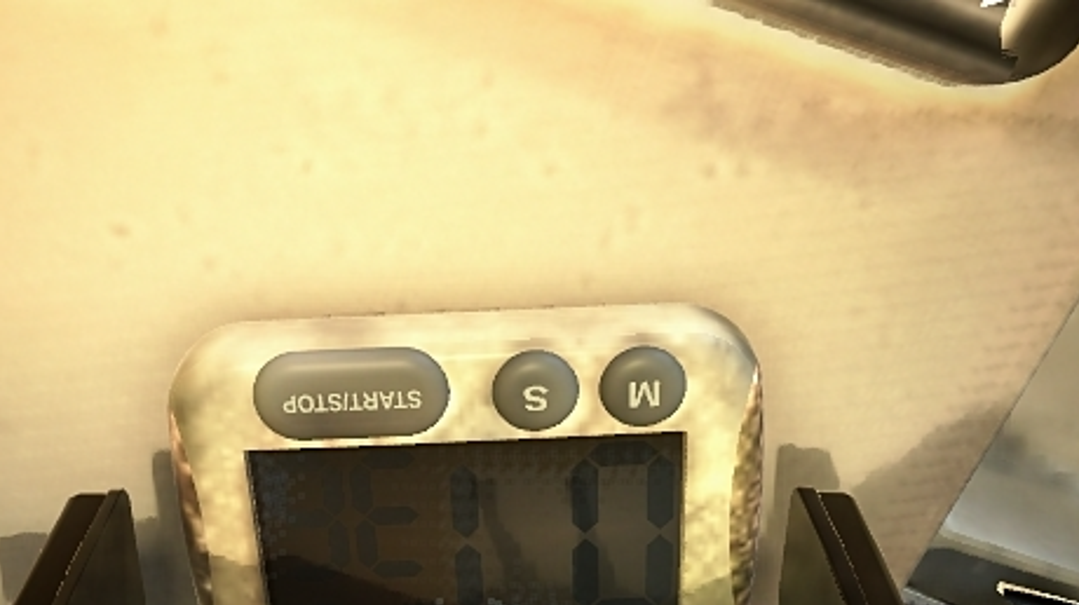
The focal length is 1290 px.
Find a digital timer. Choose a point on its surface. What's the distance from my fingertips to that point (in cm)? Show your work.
Where the fingertips would meet: pixel (466, 497), depth ~ 18.2 cm
Digital timer: pixel (557, 427), depth ~ 18.1 cm
Ahead = object depth - fingertip depth = 18.1 - 18.2 = -0.1 cm
Right of the fingertips ~ 1.3 cm
Down from the fingertips ~ -1.0 cm
Straight-line distance = sqrt(ahead**2 + right**2 + down**2) = sqrt((-0.1)**2 + 1.3**2 + (-1.0)**2) = 1.6 cm
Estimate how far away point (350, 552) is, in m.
0.19
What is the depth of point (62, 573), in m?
0.15
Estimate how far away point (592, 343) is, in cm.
17.6
